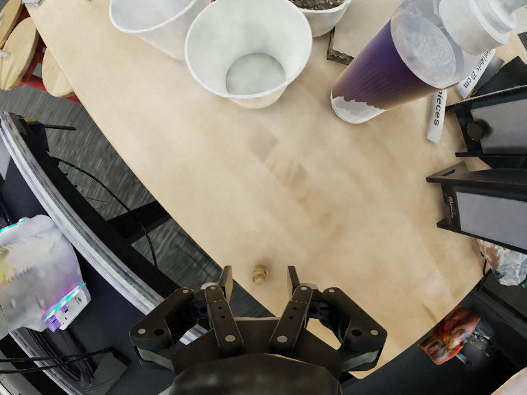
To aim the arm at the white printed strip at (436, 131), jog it 18 centimetres to the right and 13 centimetres up.
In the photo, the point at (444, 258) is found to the right of the gripper.
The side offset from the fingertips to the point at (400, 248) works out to 16 centimetres to the right.
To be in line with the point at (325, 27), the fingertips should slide 6 centimetres to the right.
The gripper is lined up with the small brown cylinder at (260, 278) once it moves 0 centimetres to the right and 1 centimetre down.
